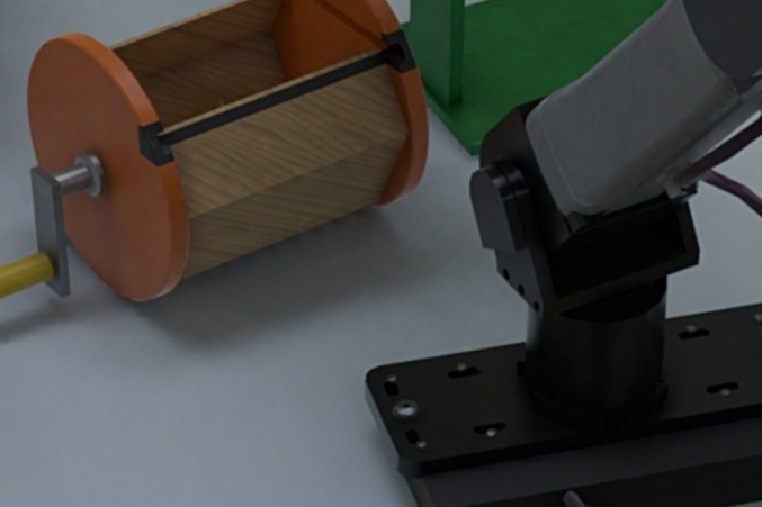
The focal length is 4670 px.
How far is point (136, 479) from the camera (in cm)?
209.8
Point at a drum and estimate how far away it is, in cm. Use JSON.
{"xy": [324, 130], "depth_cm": 217.4}
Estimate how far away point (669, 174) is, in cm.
197.1
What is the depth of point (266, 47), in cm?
228.1
